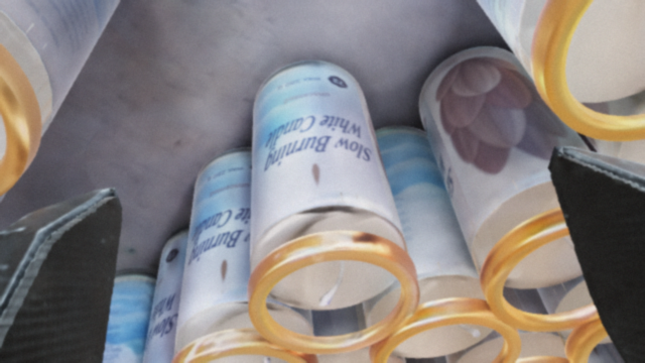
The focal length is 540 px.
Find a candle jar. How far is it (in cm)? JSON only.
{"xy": [342, 217], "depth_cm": 20.5}
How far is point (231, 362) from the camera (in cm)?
27.9
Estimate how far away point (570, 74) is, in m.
0.180
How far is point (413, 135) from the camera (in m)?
0.326
